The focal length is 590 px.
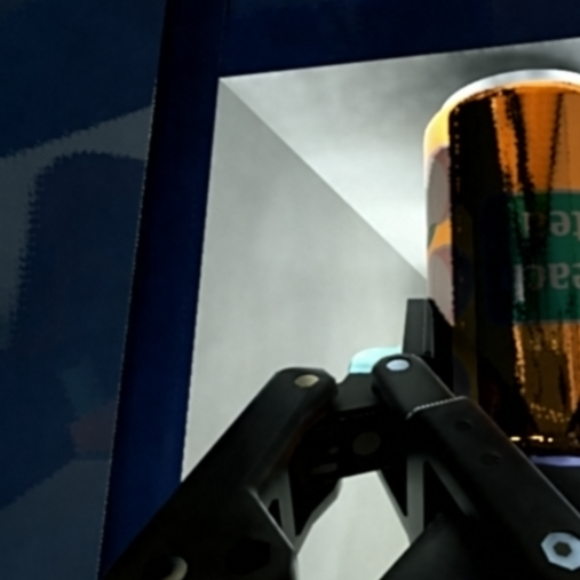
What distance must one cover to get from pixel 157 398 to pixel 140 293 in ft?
0.099

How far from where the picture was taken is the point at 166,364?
6.67 inches

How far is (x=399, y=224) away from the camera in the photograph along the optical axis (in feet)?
1.032

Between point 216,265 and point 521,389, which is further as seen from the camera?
point 216,265

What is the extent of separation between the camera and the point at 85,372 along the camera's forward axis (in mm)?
133

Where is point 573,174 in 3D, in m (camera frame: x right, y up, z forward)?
(0.067, 0.027, 0.128)

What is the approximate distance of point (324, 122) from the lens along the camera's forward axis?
0.203m

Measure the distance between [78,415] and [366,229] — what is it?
8.21 inches

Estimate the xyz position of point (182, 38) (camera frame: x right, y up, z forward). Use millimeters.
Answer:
(-31, 78, 189)

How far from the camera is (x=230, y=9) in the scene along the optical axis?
0.186m

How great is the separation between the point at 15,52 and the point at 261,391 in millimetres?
79

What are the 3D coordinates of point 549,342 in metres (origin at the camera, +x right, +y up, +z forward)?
(0.058, -0.012, 0.123)

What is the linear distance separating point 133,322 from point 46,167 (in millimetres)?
60

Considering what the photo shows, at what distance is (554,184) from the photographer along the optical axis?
128 mm

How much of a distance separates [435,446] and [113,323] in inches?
3.13

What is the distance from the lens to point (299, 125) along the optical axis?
0.206m

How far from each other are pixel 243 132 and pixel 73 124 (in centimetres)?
7.0

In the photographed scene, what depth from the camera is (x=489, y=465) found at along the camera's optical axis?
8.2 centimetres

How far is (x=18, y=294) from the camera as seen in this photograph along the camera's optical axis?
121mm
